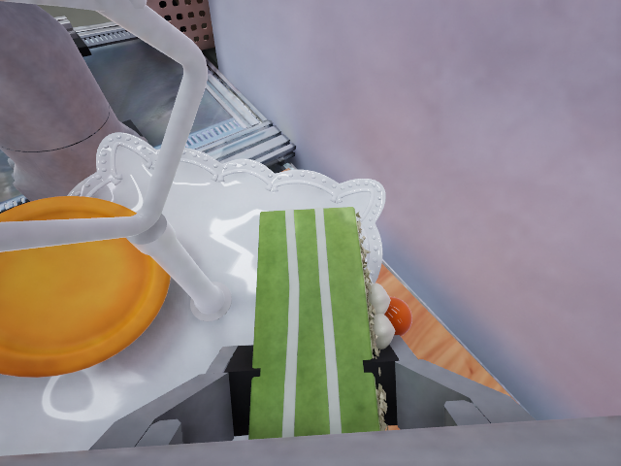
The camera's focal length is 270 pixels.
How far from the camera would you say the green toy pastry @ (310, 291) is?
It's roughly 3.1 in from the lens.
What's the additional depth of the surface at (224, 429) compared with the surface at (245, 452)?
Approximately 1.3 in.
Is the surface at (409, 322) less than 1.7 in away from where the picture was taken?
no
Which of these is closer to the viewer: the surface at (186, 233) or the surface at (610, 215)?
I'd say the surface at (186, 233).
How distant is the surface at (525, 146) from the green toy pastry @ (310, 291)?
They're about 10.6 in apart.
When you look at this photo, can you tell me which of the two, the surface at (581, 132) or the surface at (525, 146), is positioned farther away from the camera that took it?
The surface at (525, 146), by depth.
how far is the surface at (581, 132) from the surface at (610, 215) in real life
2.9 in or so.
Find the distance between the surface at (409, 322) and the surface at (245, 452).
Around 2.5 in, point to point.
